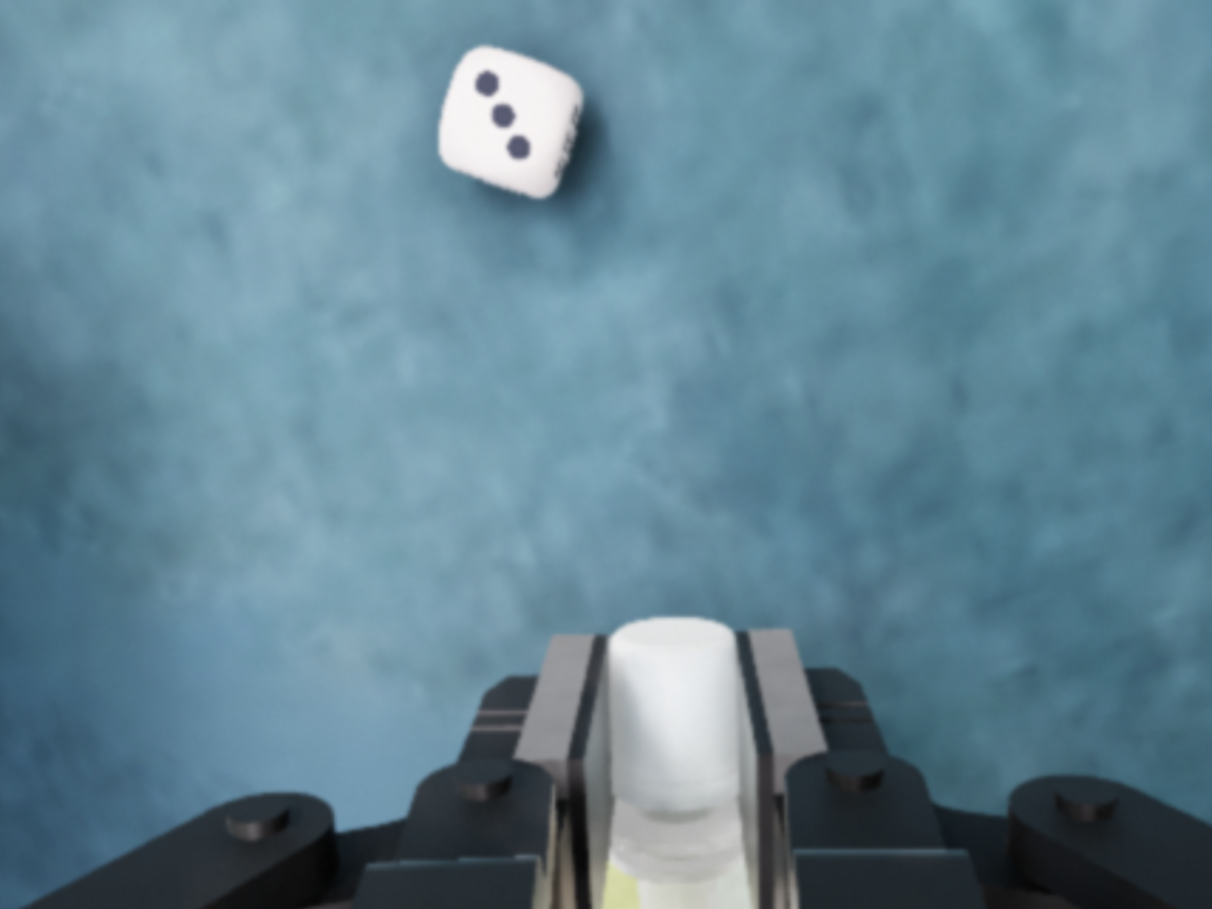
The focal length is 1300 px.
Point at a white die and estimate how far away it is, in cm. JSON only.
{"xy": [479, 137], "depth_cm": 18.8}
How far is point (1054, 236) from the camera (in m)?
0.21
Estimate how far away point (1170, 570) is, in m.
0.22
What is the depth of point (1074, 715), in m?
0.22
